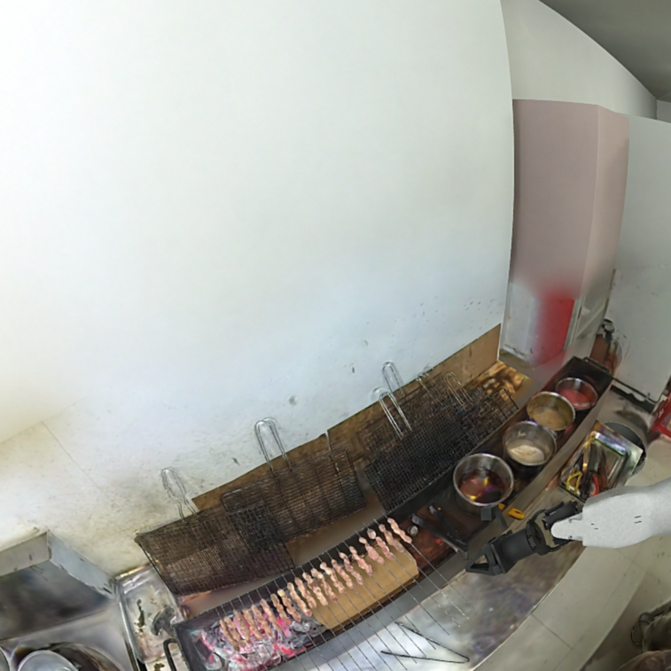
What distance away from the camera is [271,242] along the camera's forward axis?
0.70 m

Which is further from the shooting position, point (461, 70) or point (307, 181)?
point (461, 70)

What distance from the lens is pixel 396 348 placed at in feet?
3.50

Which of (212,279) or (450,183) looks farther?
(450,183)

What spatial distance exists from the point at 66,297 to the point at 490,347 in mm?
1484

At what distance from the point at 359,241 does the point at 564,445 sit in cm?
79.4

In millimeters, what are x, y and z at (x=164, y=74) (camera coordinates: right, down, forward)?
(-303, -462, 437)

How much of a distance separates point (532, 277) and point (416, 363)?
84.0 cm

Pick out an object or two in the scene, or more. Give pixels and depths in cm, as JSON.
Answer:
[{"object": "metal tray", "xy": [612, 449], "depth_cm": 96.0}, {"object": "wire grill basket", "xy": [405, 449], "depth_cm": 103.7}, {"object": "metal pot", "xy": [474, 488], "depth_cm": 81.8}]

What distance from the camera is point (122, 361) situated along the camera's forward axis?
0.62 metres

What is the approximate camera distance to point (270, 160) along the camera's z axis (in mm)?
624

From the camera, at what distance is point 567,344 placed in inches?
56.13

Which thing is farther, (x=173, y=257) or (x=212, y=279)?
(x=212, y=279)

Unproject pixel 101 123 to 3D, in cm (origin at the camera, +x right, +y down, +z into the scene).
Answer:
(-40.2, -36.4, 42.1)

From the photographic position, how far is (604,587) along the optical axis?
3.421 feet

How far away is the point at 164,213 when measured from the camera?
55.9 cm

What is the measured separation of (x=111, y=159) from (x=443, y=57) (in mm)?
856

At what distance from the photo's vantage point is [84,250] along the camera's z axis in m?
0.50
